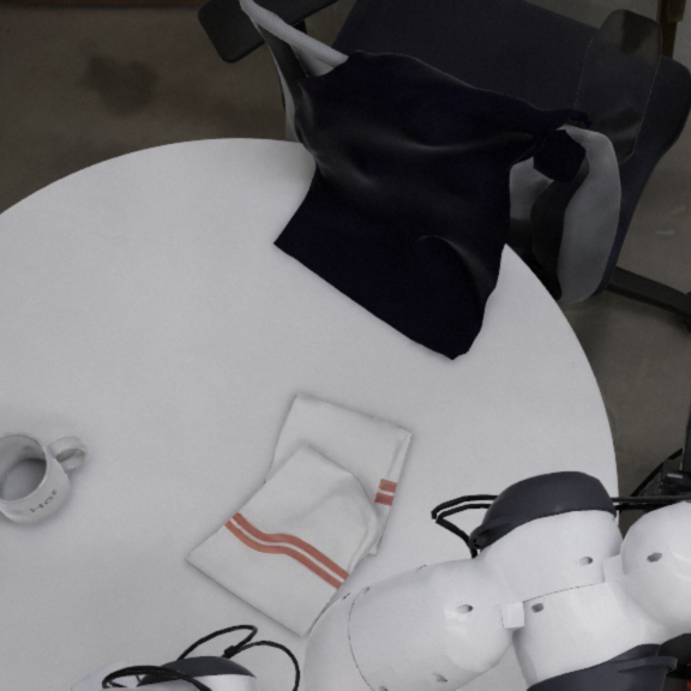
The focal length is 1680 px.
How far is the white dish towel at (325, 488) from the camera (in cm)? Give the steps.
Actual span ≈ 25.8 cm
Endpoints: (249, 604), (374, 417)
Span in pixels = sqrt((374 - 249)^2 + (604 - 417)^2) = 225 px
Distance = focal length * actual span / span in pixels = 1680 * 25.8 / 225 = 192.6 cm
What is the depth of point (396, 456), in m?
1.929
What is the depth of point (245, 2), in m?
1.790
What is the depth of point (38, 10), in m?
3.027
